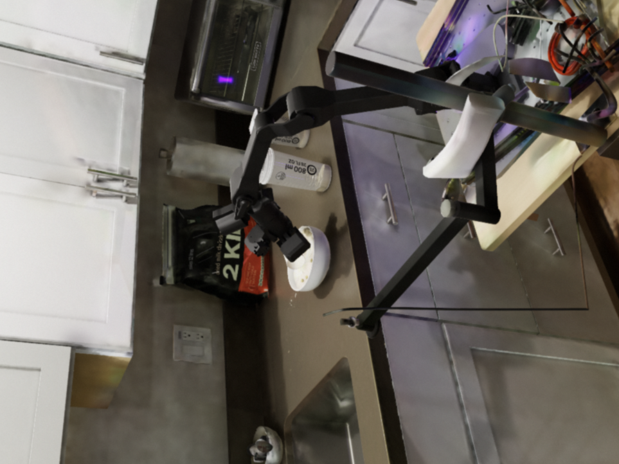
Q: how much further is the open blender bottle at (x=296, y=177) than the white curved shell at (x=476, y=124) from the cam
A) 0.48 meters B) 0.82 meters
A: B
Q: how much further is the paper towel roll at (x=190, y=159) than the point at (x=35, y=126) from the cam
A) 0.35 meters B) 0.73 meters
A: A
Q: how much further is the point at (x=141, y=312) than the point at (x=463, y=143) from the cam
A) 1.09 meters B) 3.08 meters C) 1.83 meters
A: A
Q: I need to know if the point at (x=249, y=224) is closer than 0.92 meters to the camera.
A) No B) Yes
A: A
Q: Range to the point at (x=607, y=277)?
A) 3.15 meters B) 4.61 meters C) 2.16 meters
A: C
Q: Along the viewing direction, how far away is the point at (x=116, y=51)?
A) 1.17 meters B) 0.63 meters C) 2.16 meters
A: C
